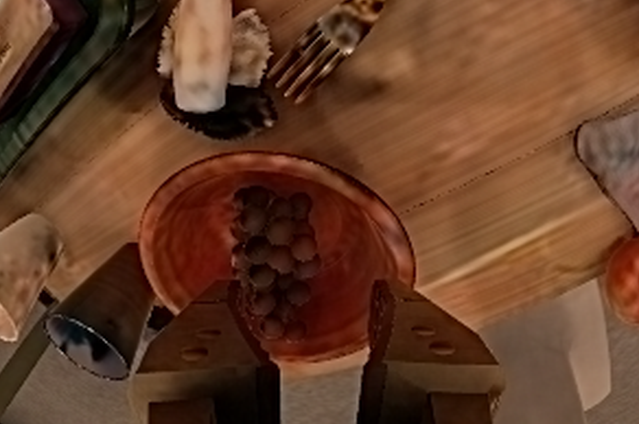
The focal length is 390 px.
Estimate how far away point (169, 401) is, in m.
0.073
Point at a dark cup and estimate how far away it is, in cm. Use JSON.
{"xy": [93, 311], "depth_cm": 23.2}
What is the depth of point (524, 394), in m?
0.390
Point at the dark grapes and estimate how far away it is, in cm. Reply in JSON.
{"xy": [254, 254], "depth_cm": 20.7}
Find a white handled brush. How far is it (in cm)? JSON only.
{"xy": [208, 77], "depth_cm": 19.1}
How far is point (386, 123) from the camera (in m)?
0.229
